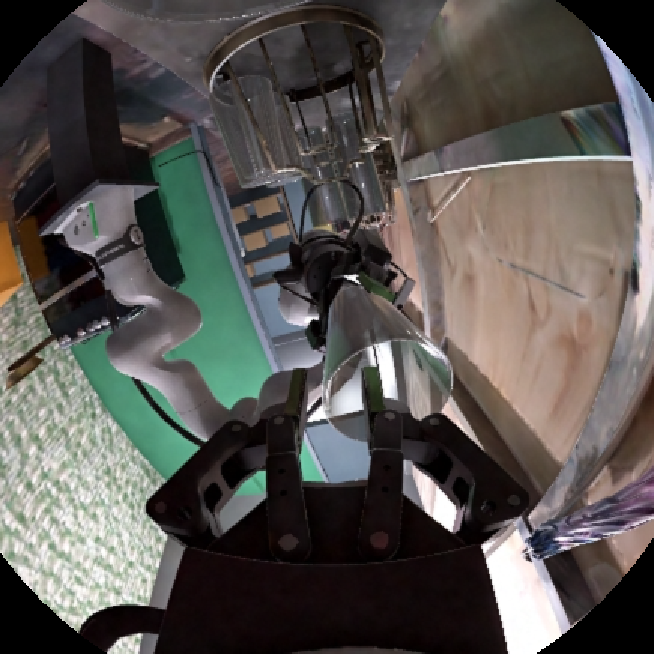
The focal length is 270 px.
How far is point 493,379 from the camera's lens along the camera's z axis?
548mm

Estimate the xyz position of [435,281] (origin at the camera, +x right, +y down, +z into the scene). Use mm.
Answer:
(313, -129, 740)

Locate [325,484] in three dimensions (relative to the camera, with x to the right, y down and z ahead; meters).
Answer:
(0.000, 0.056, 0.086)

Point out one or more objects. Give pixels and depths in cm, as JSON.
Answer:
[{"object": "purple umbrella", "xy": [538, 538], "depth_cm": 22.3}]

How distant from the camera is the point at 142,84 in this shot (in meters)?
0.520

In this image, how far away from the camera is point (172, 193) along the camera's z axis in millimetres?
1239

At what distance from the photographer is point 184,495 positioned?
0.075 metres

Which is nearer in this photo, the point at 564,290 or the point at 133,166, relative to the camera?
the point at 564,290

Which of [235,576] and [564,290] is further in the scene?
[564,290]

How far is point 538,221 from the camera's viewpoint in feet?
0.954

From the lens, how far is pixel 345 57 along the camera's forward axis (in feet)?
0.736

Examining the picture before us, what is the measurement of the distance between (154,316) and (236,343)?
116.2cm

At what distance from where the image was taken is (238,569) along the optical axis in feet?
0.096

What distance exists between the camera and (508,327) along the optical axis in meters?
0.450

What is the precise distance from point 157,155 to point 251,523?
69.18 inches

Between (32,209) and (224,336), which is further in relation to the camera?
(224,336)

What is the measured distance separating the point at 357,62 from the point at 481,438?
0.734m

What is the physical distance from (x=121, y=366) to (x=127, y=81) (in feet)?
3.019
